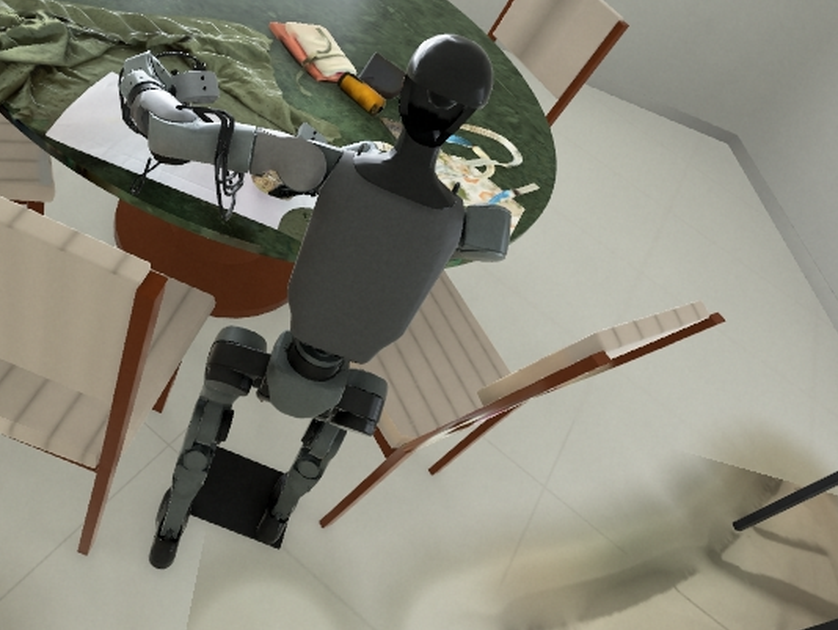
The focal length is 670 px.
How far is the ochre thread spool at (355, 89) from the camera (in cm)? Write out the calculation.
True size ≈ 12.7 cm
Endpoints: (340, 76), (382, 111)
Size in pixels = √((382 − 340)² + (111 − 76)²) = 55 px
Depth = focal length × true size ÷ size in pixels = 670 × 12.7 ÷ 55 = 154.7 cm
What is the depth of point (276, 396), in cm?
110.1
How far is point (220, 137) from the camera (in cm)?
87.5
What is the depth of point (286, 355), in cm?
109.6
